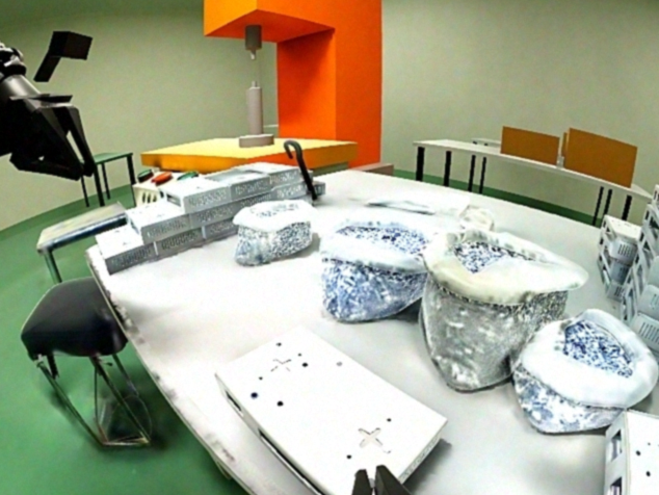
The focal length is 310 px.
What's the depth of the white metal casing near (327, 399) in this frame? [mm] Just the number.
174
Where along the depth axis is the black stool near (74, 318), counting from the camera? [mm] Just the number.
593
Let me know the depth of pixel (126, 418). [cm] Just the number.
86.8
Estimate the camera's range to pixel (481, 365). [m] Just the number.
0.199
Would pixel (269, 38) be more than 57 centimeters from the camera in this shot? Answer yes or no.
Yes
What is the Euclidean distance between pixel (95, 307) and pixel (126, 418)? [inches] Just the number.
21.9
